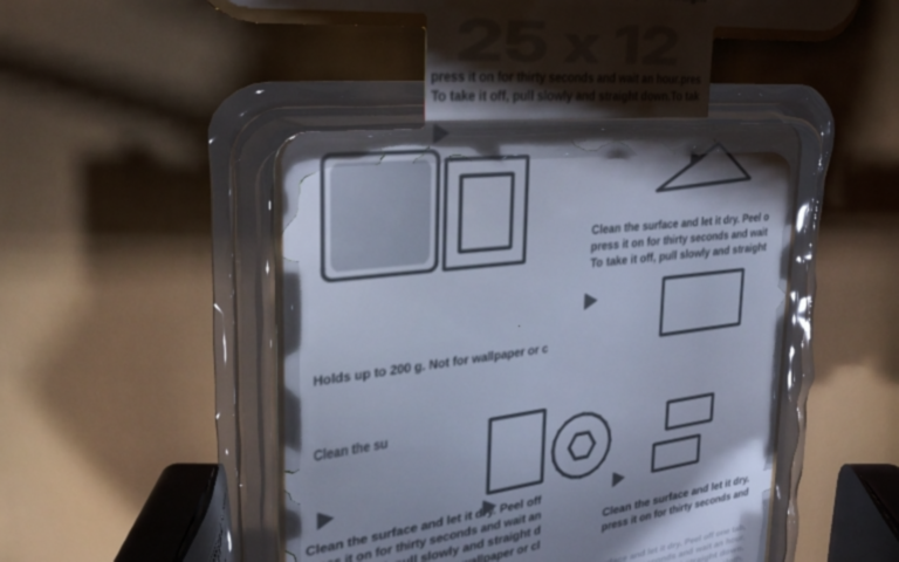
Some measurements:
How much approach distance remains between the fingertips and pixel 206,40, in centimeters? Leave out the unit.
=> 4.6
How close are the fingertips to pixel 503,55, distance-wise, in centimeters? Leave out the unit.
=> 5.7
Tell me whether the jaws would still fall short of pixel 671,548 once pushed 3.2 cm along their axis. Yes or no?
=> no
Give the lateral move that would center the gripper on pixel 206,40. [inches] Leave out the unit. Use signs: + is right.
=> -1.9
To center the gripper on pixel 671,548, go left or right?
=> right
